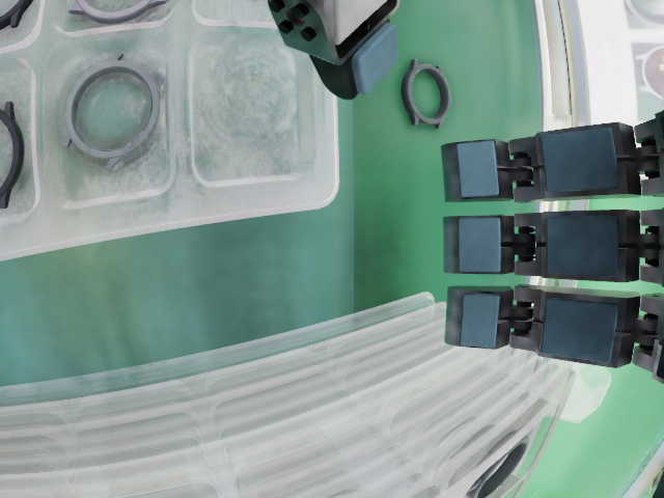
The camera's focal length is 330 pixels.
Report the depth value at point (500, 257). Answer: Point (500, 257) sits about 0.12 m away.
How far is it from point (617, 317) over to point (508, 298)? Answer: approx 0.05 m
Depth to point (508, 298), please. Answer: That's 0.12 m.
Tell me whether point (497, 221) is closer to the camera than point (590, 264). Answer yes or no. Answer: No
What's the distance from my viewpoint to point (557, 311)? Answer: Approximately 0.10 m.
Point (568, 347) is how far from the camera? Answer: Close to 0.10 m.
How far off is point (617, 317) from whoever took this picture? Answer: It's 0.09 m away.
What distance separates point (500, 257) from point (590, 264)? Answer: Roughly 0.04 m.
